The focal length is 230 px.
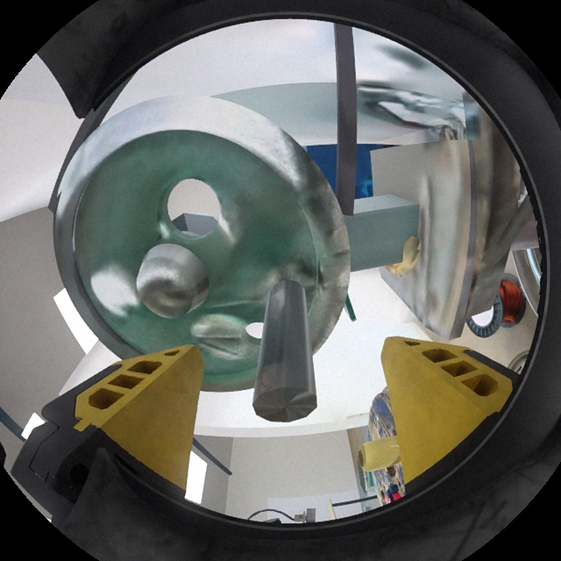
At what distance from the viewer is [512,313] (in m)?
0.655

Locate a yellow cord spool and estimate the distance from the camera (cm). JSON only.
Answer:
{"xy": [370, 455], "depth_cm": 36.8}

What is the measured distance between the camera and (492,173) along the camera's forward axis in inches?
3.19

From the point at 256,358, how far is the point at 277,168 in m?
0.149

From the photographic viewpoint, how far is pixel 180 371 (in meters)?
0.077

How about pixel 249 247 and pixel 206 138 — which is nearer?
pixel 206 138

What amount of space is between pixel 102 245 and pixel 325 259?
0.535 ft

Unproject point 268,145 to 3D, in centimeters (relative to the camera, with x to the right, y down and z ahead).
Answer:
(-0.6, -7.1, 10.6)

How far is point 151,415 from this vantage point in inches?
2.15

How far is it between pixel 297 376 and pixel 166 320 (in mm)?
138

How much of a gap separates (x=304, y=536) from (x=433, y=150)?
0.645ft

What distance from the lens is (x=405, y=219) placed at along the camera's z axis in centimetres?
17.2

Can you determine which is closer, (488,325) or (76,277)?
(76,277)

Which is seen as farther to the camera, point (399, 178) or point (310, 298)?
point (399, 178)

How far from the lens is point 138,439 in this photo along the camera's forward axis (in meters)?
0.046

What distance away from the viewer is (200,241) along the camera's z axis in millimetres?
139

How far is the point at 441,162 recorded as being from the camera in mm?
120

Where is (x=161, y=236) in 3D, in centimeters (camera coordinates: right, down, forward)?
(-7.8, -2.9, 13.6)
